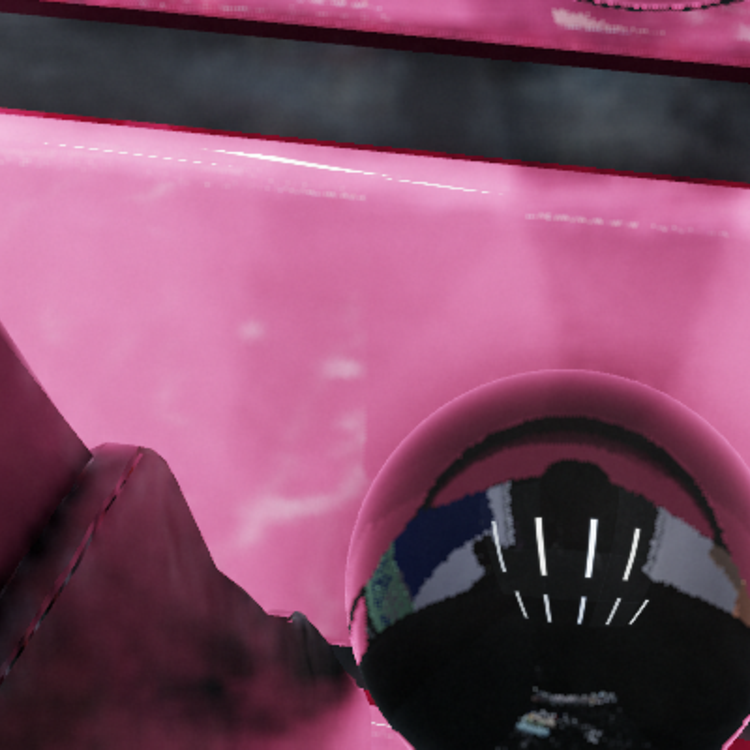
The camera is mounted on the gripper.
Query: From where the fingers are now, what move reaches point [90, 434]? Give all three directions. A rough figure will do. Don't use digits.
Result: left by four centimetres, then up by one centimetre, then forward by one centimetre
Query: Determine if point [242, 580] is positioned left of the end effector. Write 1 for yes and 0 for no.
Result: 1
